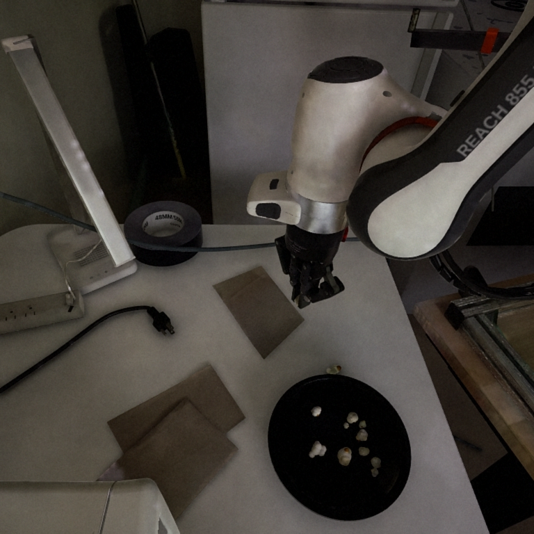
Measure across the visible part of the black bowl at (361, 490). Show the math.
Real size ~ 18.0 cm
Edge pixels: (291, 495), (387, 399)
Size in pixels = sqrt((387 - 291)**2 + (495 - 399)**2) = 136 px
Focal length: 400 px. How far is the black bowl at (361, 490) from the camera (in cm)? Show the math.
Distance = focal length * real size / size in pixels = 400 * 18.0 / 136 = 52.9 cm
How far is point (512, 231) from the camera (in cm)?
136.9
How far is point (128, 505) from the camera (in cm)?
22.3
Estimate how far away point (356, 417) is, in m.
0.567
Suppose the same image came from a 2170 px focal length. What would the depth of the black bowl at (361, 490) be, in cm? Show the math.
Distance = focal length * real size / size in pixels = 2170 * 18.0 / 136 = 287.2 cm
